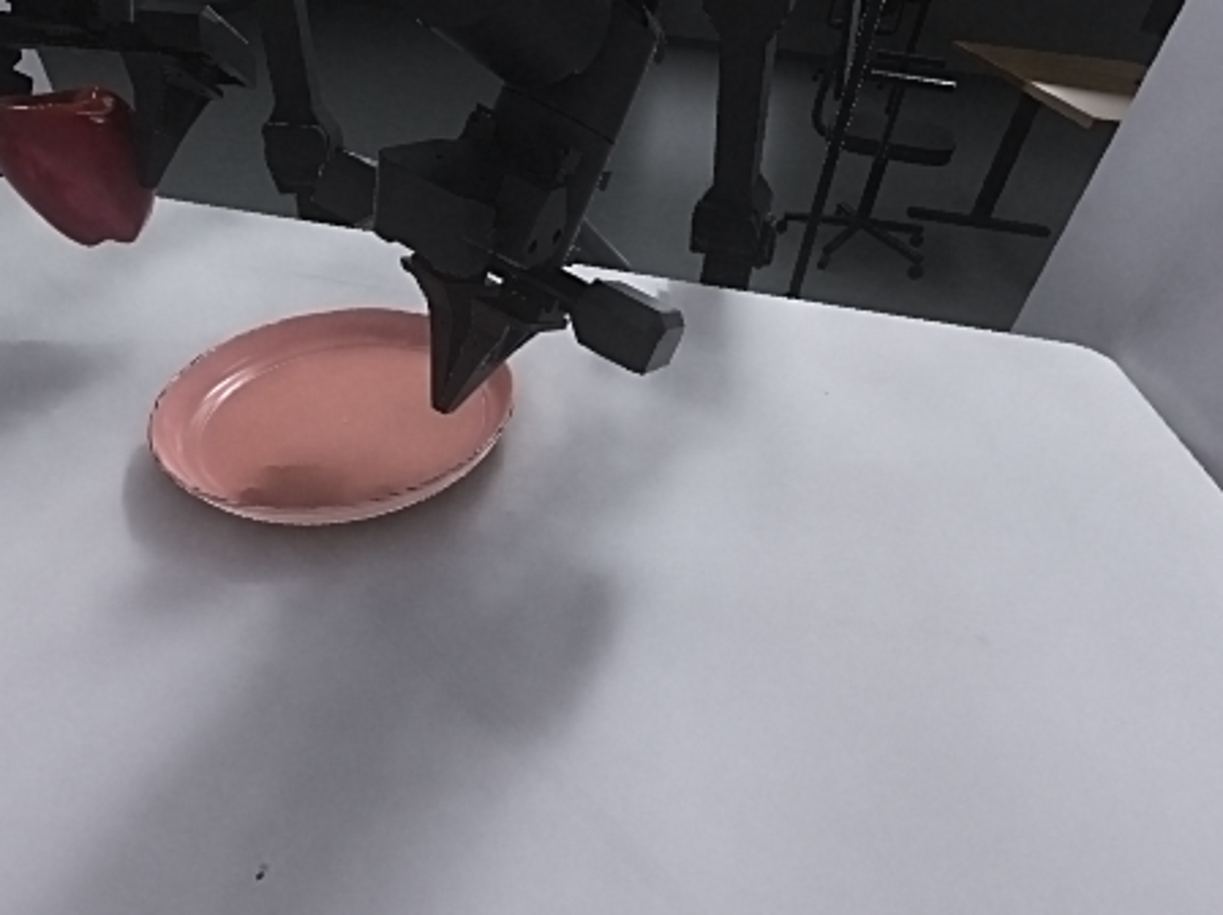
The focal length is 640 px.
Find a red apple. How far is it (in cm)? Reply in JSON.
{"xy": [74, 145], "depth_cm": 36.5}
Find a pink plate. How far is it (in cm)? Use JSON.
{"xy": [355, 420], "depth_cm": 39.7}
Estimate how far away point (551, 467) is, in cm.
38.6
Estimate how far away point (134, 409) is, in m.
0.39
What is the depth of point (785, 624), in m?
0.31
